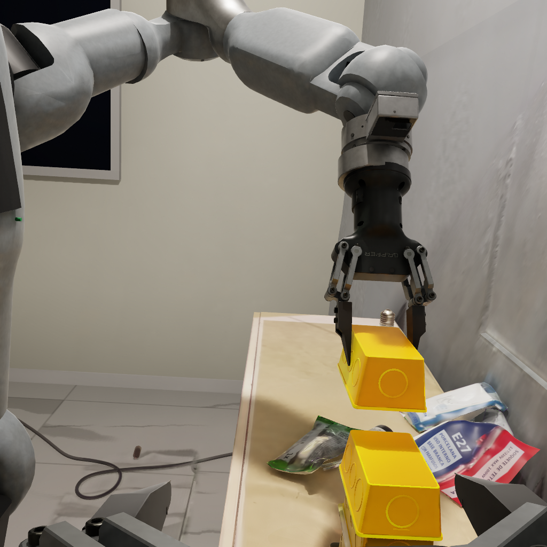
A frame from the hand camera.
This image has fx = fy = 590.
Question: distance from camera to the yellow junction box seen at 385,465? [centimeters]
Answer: 47.8 cm.

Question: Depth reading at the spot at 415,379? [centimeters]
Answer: 50.9 cm.

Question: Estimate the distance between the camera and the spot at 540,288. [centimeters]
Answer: 78.3 cm.

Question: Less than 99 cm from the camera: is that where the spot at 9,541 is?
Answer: Nope.

